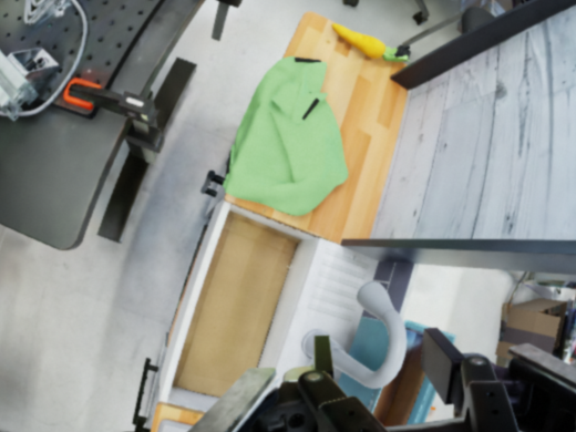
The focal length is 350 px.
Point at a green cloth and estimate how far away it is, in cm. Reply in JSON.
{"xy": [292, 164], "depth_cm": 52.3}
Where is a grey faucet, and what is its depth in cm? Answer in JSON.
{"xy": [378, 306], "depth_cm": 39.6}
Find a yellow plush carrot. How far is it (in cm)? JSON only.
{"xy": [351, 37], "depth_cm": 54.2}
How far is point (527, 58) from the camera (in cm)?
33.8
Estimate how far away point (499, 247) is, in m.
0.286
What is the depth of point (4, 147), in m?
0.276
